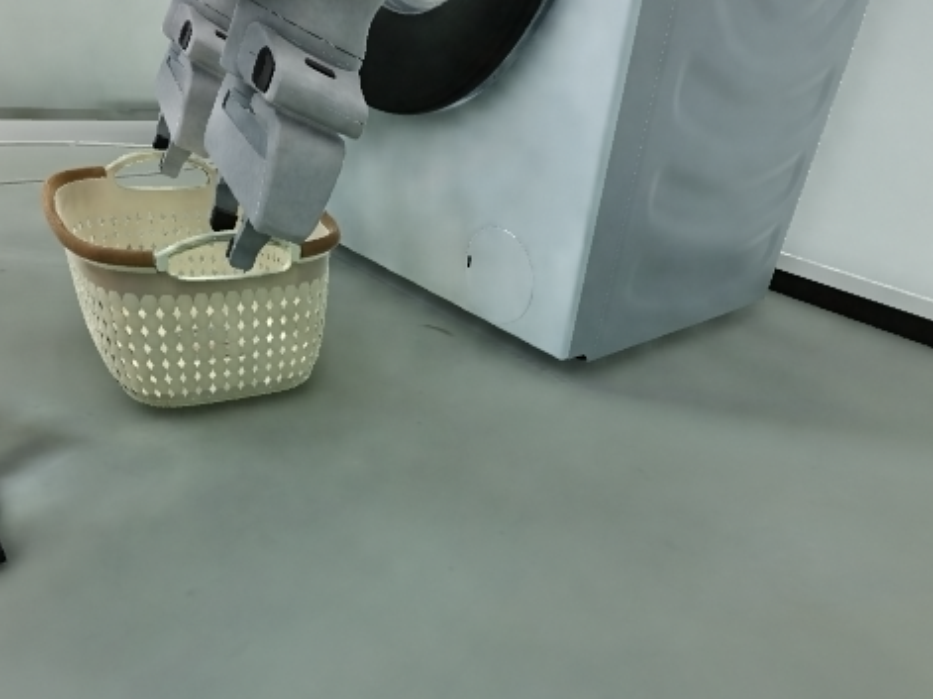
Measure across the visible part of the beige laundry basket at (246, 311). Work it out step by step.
Actual span ≈ 21.6 cm
Opposite edges: (77, 293), (330, 251)
Apparent span = √((330 − 77)² + (293 − 251)²) = 256 px
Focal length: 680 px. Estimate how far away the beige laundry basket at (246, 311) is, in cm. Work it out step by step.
Depth = focal length × actual span / apparent span = 680 × 21.6 / 256 = 57.4 cm
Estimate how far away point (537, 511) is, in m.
0.549
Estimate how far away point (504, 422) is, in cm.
66.4
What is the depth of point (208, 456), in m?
0.562
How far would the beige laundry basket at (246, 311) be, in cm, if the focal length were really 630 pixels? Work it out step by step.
Depth = focal length × actual span / apparent span = 630 × 21.6 / 256 = 53.2 cm
